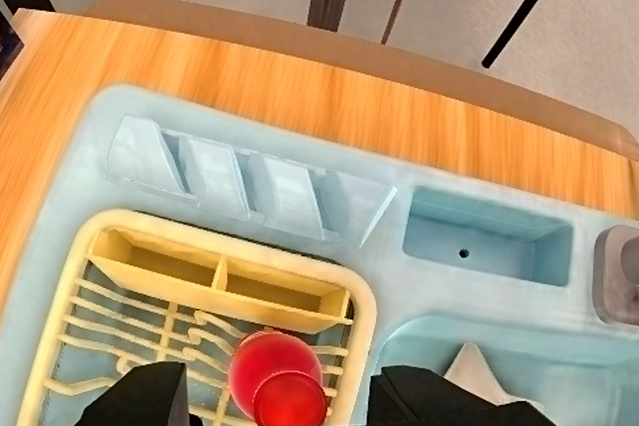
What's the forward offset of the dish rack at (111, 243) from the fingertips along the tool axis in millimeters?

Around 104mm forward.

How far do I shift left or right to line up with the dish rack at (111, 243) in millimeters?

My estimate is 74mm to the left.

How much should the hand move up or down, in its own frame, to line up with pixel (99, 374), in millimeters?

The gripper should go 52mm down.

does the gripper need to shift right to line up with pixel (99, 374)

no

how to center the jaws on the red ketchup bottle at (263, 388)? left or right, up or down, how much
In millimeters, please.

Translate 5mm to the left and 6mm up.

